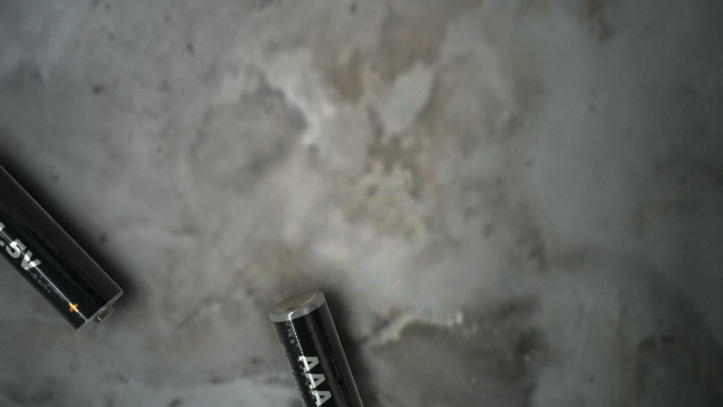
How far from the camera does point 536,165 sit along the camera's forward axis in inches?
4.46

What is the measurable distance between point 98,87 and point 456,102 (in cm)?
6.5

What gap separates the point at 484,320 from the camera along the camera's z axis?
0.390 feet

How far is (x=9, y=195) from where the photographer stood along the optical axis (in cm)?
10.8

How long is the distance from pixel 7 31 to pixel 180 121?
3.4 cm

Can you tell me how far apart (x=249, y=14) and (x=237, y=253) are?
0.044m

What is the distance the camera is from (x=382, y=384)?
121mm

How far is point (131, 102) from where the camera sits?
0.371 feet

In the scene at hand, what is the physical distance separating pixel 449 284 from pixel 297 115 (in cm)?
4.2

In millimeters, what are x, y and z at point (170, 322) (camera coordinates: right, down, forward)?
(-37, 23, 120)

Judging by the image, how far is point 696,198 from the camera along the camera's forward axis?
0.373ft

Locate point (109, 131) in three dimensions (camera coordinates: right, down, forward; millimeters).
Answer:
(-46, -13, 114)

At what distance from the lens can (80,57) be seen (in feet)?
0.367

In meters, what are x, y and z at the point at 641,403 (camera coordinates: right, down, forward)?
(0.055, 0.039, 0.121)

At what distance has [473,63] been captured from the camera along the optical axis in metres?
0.111

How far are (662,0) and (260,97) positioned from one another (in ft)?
0.238

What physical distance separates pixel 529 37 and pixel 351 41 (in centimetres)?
3.1

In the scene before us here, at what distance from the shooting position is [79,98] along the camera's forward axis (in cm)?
11.3
